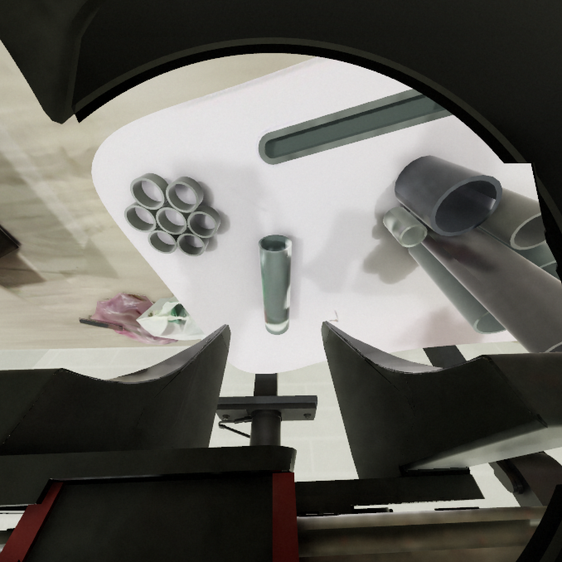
Distance between the short thick grey pipe seen at 454,201 and point 491,181 please
Roughly is fine.
Around 0.04 m, point to point.

Work out which of point 491,181 and point 447,215 is closer to the camera.
Going with point 491,181.

is the short thick grey pipe seen at 454,201 behind point 552,506 depth-wise
Write 1 for yes and 0 for no.
1

